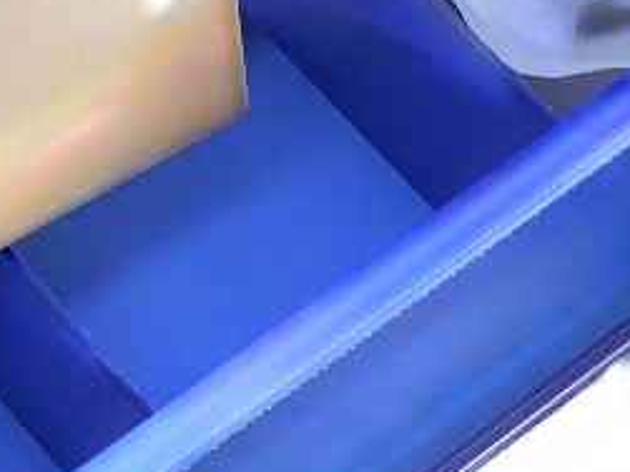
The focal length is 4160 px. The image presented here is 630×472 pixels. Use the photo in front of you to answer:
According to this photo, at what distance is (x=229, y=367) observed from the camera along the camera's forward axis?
2.891ft

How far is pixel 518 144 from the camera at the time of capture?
3.143 ft

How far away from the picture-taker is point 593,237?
0.96 m

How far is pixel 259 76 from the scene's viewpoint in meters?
1.06

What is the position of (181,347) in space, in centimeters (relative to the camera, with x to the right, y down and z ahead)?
(-3.3, 2.7, 102.0)

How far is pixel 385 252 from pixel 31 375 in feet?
0.38

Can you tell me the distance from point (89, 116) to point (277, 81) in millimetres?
188

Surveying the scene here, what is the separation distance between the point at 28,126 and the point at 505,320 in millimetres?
148

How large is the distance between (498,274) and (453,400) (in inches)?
1.88

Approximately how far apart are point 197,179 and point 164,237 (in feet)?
0.06

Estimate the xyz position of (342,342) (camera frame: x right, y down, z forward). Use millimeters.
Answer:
(6, 23, 883)

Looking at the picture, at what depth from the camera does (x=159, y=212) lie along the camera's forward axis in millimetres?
1039

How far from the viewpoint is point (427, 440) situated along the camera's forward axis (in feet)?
3.23

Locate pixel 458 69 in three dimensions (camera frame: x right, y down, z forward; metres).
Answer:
(0.033, -0.039, 0.961)

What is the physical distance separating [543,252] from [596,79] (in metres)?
0.05

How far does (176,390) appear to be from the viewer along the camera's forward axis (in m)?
1.01

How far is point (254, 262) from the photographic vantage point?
1.03 m

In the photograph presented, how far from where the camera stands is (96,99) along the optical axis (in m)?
0.87
